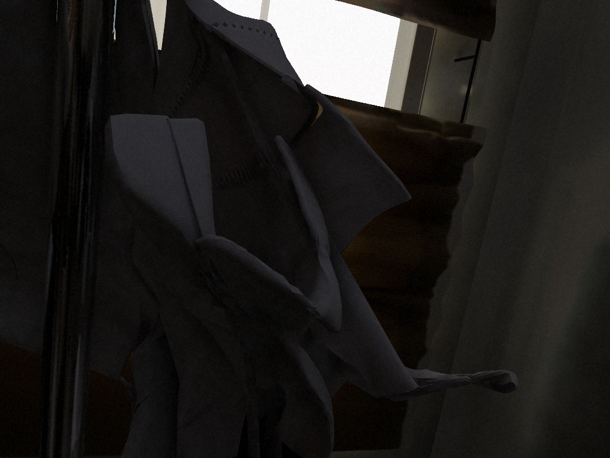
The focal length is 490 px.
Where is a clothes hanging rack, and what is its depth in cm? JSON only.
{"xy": [75, 169], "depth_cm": 18.8}
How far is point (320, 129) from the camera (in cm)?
12.3
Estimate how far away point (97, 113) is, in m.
0.185
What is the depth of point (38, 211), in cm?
24.2
